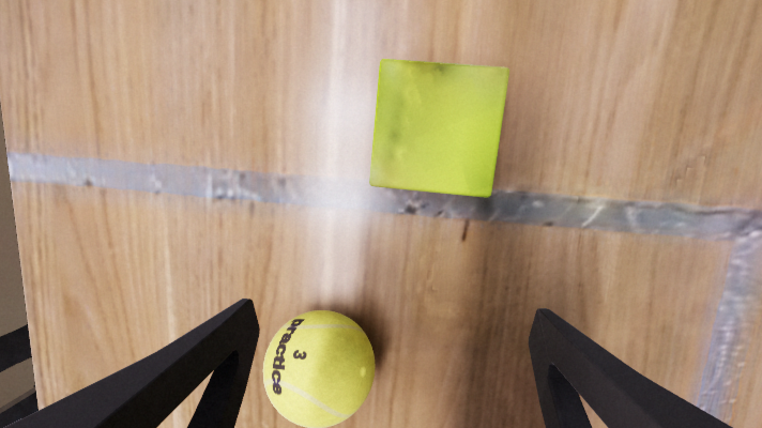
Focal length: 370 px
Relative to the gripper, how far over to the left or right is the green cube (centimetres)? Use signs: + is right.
1.5
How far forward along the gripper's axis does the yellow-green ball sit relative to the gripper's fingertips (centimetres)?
4.9
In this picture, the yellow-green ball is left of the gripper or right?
left
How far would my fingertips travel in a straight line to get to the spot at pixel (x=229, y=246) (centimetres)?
16.8
